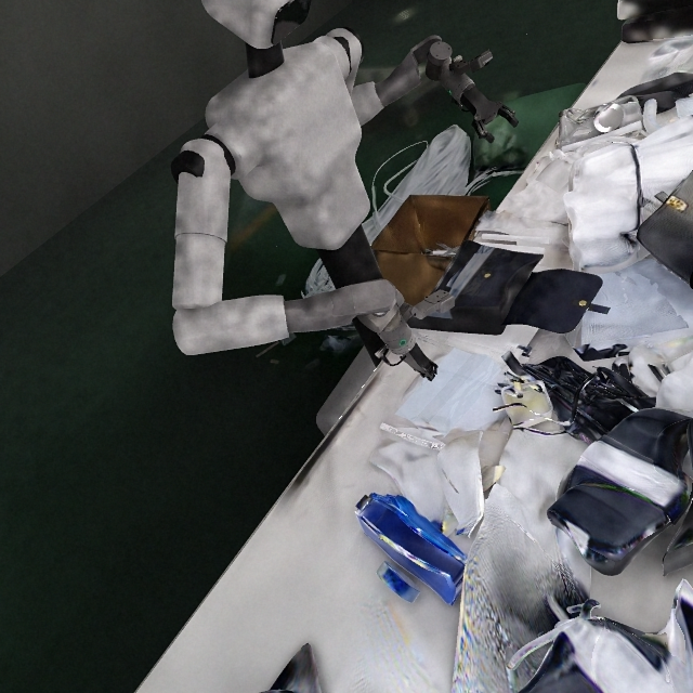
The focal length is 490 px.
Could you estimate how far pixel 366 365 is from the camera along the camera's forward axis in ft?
5.965

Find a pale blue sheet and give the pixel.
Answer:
(455, 383)

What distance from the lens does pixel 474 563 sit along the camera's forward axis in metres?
0.753

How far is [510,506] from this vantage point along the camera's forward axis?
2.684 feet

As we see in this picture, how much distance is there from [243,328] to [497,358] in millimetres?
566

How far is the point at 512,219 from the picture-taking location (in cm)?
137.2

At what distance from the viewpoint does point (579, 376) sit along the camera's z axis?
37.63 inches

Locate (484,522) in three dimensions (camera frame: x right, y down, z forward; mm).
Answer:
(224, 285, 790)

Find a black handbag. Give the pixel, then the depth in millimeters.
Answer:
(496,292), 1064 millimeters

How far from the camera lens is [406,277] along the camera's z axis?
2.053 m

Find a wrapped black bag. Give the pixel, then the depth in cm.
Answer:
[625, 475], 74.1 cm

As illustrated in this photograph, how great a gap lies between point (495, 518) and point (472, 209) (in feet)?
5.171

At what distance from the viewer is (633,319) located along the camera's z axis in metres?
1.003

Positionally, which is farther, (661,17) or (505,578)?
(661,17)

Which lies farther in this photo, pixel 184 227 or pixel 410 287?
pixel 410 287

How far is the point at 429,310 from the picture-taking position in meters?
0.954

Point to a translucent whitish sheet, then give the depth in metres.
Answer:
(406, 469), 0.977 metres

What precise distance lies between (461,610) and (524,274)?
0.711 metres

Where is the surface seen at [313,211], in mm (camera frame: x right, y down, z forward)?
(-71, -291, 1054)

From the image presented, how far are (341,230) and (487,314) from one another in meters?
0.376
